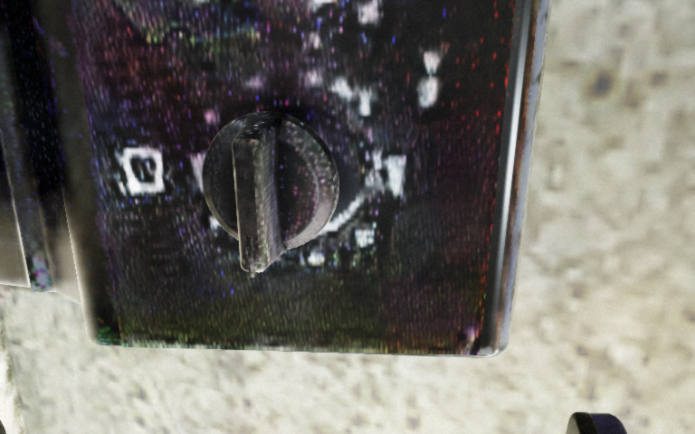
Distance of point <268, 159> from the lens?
176 millimetres
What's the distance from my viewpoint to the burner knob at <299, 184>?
185 millimetres
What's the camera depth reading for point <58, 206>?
254 millimetres
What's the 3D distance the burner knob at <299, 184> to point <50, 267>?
151 millimetres
